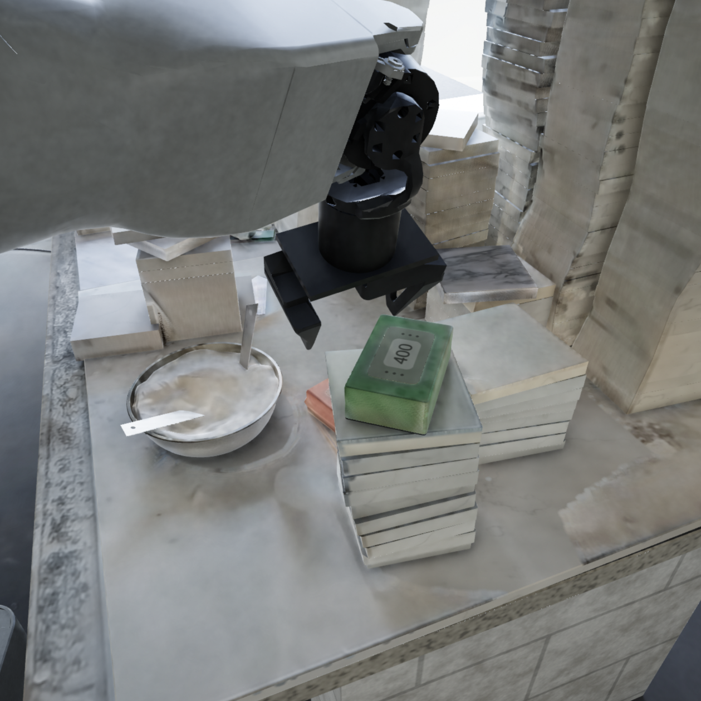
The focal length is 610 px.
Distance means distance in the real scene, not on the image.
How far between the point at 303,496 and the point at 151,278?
31.4cm

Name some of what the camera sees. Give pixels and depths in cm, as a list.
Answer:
- green sanding block [406,348]: 44.1 cm
- veined marble tile [488,263]: 68.8 cm

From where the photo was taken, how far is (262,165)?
269mm

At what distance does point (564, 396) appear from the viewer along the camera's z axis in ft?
1.78

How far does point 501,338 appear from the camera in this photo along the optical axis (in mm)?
557

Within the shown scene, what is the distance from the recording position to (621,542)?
20.03 inches

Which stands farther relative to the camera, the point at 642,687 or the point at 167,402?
the point at 642,687

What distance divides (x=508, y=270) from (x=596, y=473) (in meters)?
0.23

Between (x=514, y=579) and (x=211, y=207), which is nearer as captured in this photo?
(x=211, y=207)

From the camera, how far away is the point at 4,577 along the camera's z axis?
140.5 centimetres

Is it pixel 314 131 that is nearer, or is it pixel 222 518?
pixel 314 131

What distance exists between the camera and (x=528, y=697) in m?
0.97

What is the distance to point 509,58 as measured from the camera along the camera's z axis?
689mm

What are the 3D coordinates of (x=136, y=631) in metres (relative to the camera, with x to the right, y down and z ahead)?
(-0.158, 0.208, 0.450)

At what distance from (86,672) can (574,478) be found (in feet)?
1.42

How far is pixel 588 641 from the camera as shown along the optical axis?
0.92 metres

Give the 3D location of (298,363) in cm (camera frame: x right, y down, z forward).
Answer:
(-6.1, 1.6, 70.6)

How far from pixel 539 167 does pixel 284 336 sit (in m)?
0.36
